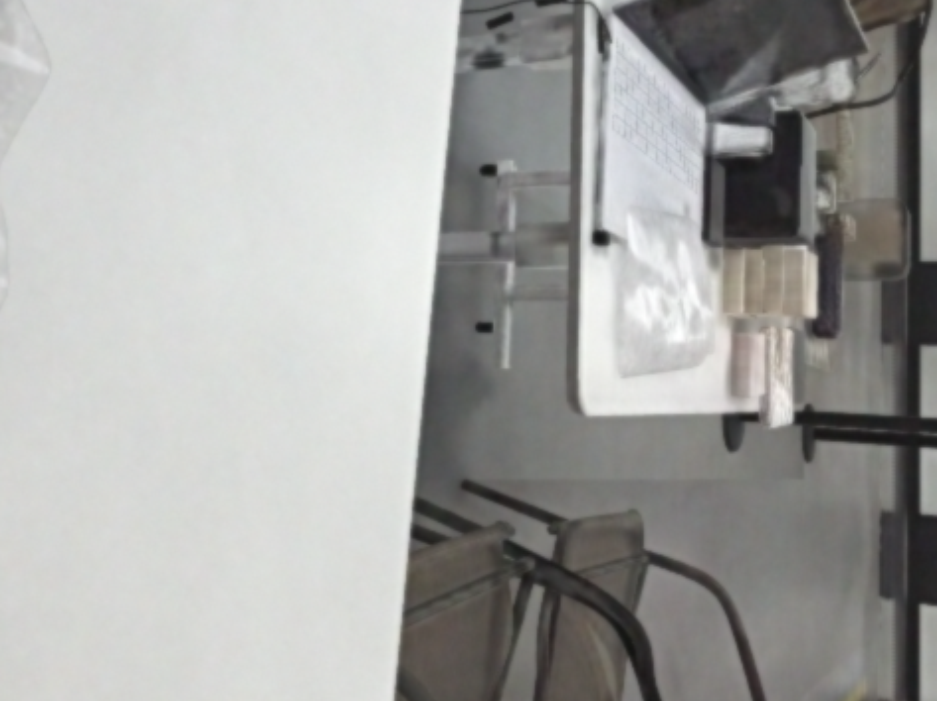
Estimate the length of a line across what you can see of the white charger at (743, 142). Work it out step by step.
Real span ≈ 9.3 cm
Endpoints: (705, 140), (772, 144)
Apparent span = √((772 - 705)² + (144 - 140)²) = 67 px
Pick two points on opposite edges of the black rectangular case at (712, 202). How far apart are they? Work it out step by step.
Real span ≈ 12.8 cm
Endpoints: (711, 247), (714, 158)
Apparent span = √((714 - 711)² + (247 - 158)²) = 89 px
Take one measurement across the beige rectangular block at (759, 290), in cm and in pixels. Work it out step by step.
Real span ≈ 10.5 cm
Endpoints: (759, 247), (759, 316)
Apparent span = 316 - 247 = 69 px
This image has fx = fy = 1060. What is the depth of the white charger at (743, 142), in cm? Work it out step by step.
Depth = focal length · real span / apparent span = 1060 · 9.3 / 67 = 147.1 cm
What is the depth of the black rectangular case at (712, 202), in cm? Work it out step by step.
Depth = focal length · real span / apparent span = 1060 · 12.8 / 89 = 152.4 cm
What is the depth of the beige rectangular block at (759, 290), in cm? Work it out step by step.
Depth = focal length · real span / apparent span = 1060 · 10.5 / 69 = 161.3 cm
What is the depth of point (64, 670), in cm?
39.9
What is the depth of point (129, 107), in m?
0.433
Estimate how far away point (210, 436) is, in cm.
47.2
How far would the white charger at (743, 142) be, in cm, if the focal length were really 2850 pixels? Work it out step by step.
Depth = focal length · real span / apparent span = 2850 · 9.3 / 67 = 395.6 cm
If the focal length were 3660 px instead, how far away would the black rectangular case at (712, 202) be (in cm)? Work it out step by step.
Depth = focal length · real span / apparent span = 3660 · 12.8 / 89 = 526.4 cm
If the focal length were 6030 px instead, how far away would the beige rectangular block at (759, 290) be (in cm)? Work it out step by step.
Depth = focal length · real span / apparent span = 6030 · 10.5 / 69 = 917.6 cm
